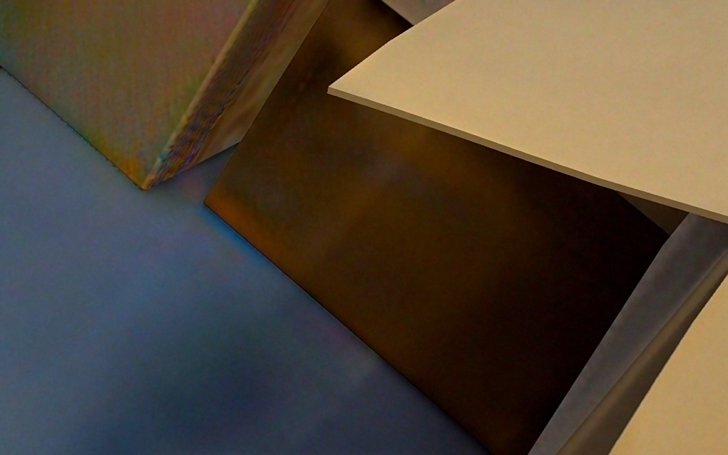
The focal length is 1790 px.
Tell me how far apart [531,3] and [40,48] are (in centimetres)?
83.4

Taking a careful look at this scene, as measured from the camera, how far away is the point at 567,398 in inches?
49.52

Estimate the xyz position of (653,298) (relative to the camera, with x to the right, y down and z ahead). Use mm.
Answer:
(191, 47, 1177)

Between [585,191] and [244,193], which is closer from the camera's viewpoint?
[585,191]

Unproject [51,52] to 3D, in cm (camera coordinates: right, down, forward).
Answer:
(-33.1, -18.5, 189.2)

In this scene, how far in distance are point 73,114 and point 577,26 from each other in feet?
2.803

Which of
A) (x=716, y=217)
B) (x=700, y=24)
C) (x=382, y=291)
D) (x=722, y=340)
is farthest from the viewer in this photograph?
(x=382, y=291)

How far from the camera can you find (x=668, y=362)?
82.1 cm

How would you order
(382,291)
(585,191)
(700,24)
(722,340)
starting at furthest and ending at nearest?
(382,291)
(585,191)
(700,24)
(722,340)

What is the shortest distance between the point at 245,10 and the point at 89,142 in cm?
25.5

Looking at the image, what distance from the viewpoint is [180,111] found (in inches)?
72.45

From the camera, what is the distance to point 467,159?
1775 mm

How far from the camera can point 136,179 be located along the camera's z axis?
6.205ft

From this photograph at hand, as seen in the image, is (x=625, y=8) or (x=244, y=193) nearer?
(x=625, y=8)

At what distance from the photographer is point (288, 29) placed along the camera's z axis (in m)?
1.913

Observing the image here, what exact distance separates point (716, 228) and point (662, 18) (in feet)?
0.654

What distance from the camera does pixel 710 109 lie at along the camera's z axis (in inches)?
41.86

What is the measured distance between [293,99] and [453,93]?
2.778 feet

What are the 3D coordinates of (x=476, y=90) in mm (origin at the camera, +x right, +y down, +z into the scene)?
(64, -78, 1020)

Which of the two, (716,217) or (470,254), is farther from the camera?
(470,254)

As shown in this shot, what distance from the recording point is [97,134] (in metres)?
1.897

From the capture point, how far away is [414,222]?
1.824m

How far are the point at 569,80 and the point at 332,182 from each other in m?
0.797
